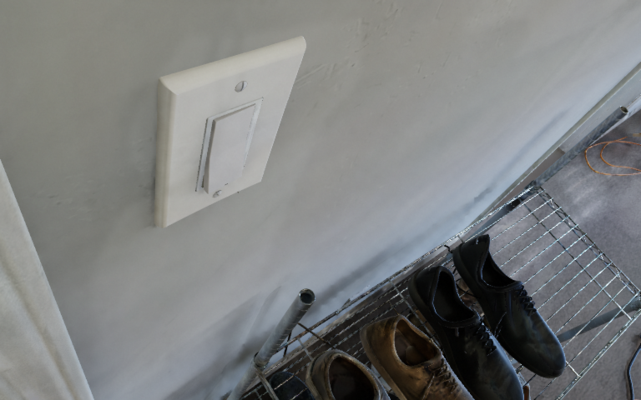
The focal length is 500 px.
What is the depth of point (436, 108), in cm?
49.7
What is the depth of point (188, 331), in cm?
56.0
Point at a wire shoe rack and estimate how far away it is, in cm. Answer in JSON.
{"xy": [564, 337], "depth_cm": 143.9}
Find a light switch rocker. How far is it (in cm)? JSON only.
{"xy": [226, 152], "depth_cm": 28.0}
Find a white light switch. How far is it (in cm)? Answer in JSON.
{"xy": [265, 80], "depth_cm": 25.1}
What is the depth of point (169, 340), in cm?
54.2
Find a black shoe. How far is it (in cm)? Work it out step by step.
Pixel: (504, 319)
Edges: (487, 320), (527, 293)
Span in the image = sqrt((527 - 487)^2 + (320 - 293)^2) = 48 px
Actual span: about 10.5 cm
Depth = focal length * actual span / span in the image = 500 * 10.5 / 48 = 109.4 cm
